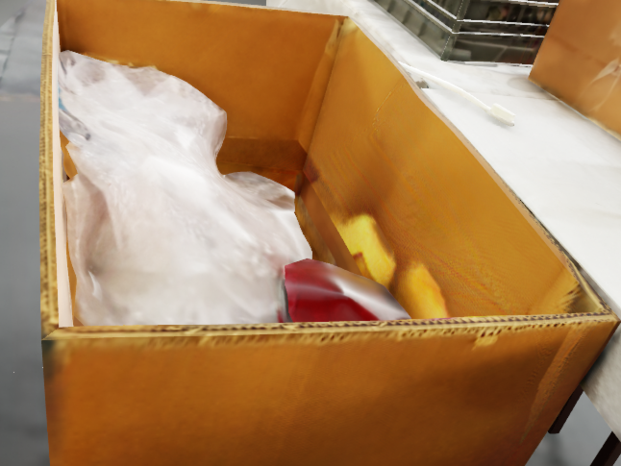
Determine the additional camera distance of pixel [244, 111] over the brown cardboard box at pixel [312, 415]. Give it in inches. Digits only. 20.9
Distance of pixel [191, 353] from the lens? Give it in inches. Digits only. 17.8
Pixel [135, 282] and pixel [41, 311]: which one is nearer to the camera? pixel [41, 311]
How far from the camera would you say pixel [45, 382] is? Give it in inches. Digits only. 17.1
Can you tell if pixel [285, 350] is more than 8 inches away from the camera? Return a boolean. True
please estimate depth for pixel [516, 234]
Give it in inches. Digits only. 26.4
